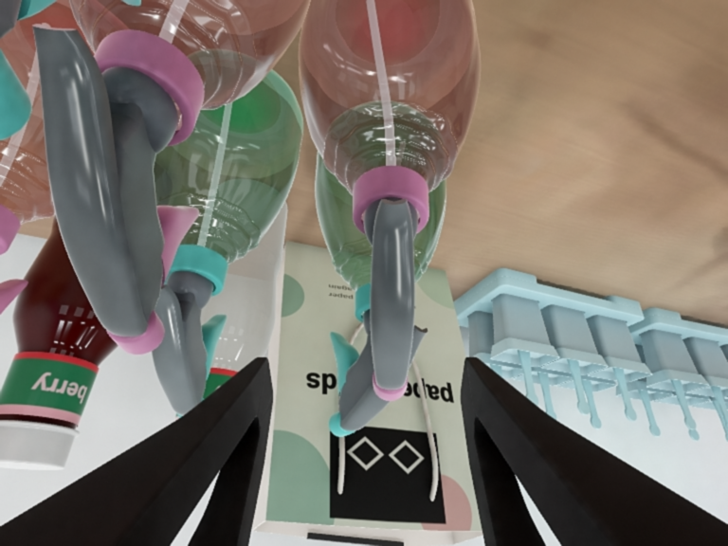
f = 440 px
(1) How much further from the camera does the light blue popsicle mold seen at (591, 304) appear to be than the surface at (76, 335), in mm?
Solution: 225 millimetres
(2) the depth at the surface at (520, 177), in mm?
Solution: 343 millimetres
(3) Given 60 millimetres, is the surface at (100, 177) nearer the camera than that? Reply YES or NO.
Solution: NO
